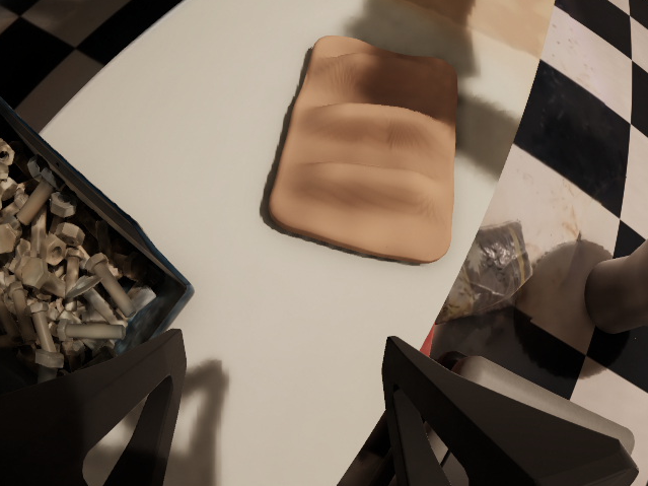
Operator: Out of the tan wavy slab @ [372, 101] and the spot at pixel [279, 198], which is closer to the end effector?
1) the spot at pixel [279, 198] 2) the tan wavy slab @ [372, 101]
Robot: 1
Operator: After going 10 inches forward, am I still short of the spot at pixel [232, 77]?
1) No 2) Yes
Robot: 1
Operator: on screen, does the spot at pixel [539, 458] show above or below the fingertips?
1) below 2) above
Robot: 1
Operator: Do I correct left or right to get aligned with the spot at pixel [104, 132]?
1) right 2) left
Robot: 2
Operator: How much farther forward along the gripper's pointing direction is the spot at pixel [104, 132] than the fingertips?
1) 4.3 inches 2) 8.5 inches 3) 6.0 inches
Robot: 3
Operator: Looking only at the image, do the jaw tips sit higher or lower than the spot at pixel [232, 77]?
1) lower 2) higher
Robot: 1
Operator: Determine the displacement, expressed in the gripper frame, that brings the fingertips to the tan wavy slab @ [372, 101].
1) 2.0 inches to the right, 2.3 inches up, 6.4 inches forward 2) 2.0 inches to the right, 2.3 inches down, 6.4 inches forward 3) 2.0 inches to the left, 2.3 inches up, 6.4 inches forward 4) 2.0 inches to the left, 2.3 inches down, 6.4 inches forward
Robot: 1
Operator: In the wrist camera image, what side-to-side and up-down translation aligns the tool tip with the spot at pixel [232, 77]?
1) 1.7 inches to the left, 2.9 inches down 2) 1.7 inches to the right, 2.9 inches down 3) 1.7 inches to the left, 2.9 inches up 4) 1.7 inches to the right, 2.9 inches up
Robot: 3
